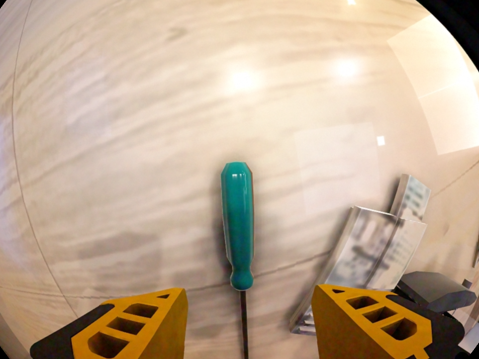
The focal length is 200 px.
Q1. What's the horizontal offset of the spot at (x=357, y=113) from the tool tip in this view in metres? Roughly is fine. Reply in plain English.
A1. From here, 0.09m right.

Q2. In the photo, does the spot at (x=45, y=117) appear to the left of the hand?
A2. yes

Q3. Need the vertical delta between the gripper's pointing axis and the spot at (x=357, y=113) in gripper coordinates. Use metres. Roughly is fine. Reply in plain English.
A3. Estimate: 0.09m up.

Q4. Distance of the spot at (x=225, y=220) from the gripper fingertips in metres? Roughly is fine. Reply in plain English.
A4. I'd put it at 0.06m.

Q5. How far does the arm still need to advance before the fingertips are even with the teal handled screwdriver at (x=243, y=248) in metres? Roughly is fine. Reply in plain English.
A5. Approx. 0.05m.

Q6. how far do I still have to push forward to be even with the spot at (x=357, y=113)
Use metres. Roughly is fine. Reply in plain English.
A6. Estimated 0.08m.

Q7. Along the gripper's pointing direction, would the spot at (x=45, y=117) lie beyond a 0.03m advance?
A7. yes

